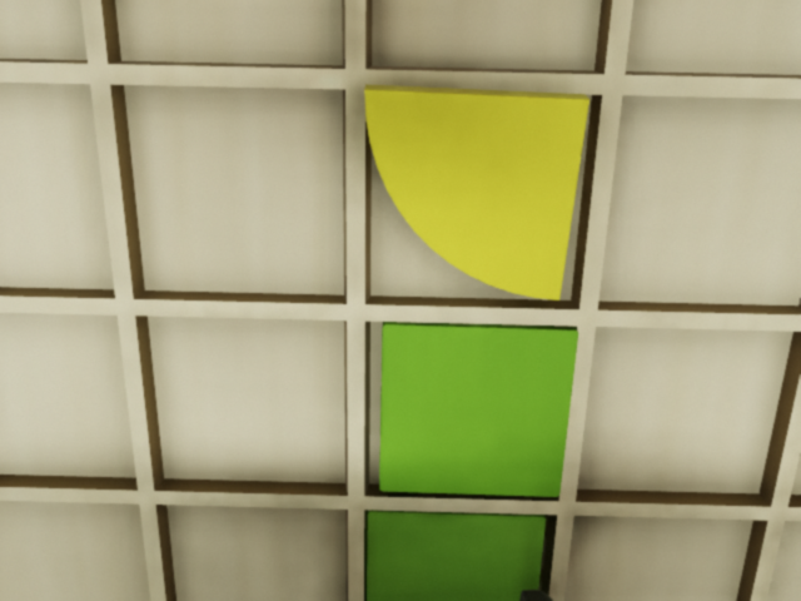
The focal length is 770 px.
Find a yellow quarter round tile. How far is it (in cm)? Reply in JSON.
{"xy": [487, 145], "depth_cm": 8.7}
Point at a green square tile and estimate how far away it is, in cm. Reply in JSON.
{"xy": [489, 387], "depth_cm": 9.9}
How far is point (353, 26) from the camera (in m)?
0.09
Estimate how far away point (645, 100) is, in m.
0.09
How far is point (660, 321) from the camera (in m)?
0.10
